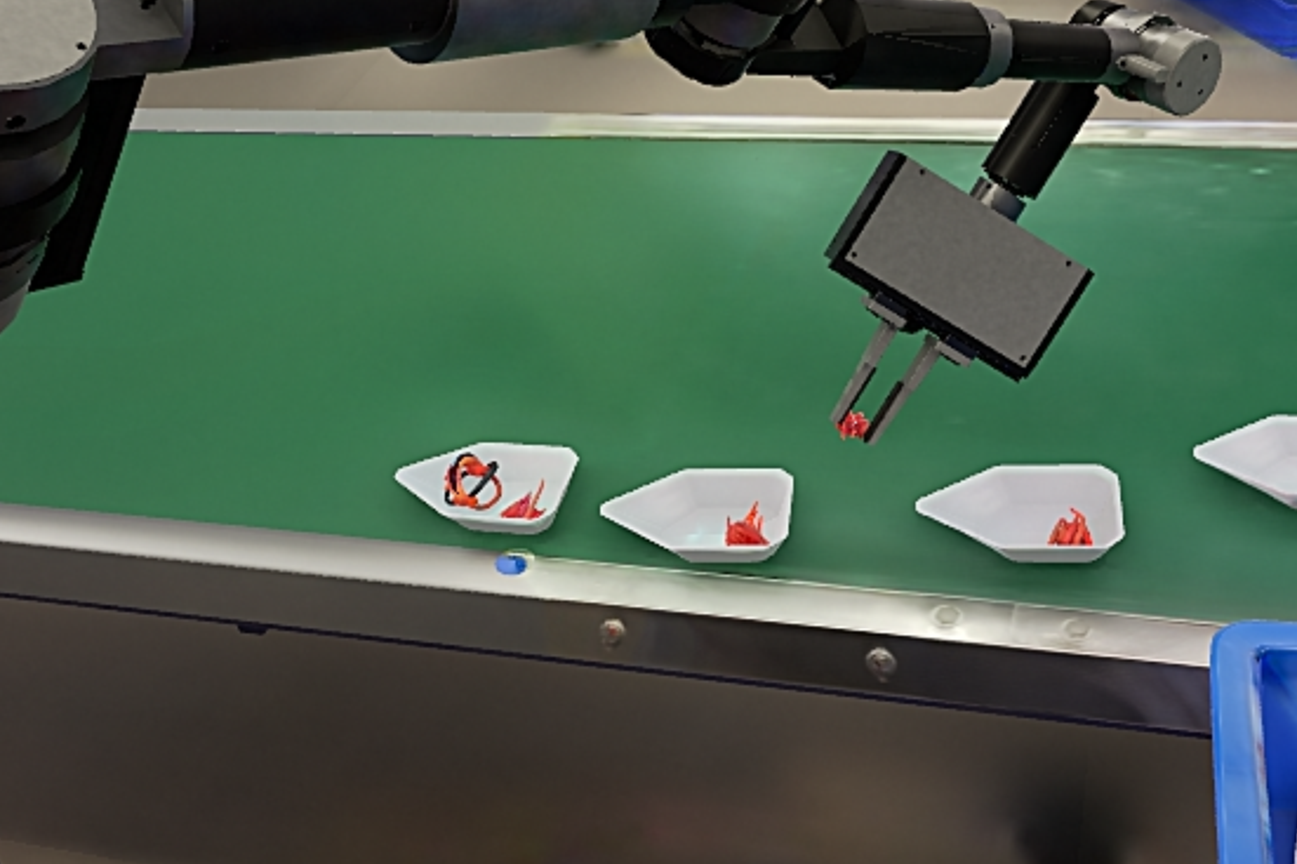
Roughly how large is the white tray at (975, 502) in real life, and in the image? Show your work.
Physical span ≈ 12.9 cm
Edge pixels: (923, 514), (1122, 514)
Span in the image = 1122 - 923 = 199 px
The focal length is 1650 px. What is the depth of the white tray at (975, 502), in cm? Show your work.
Depth = focal length · physical span / span in the image = 1650 · 12.9 / 199 = 107.0 cm
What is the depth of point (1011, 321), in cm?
108.6
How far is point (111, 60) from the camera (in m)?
0.58
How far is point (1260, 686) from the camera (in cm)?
86.7
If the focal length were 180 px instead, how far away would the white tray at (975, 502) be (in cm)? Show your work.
Depth = focal length · physical span / span in the image = 180 · 12.9 / 199 = 11.7 cm
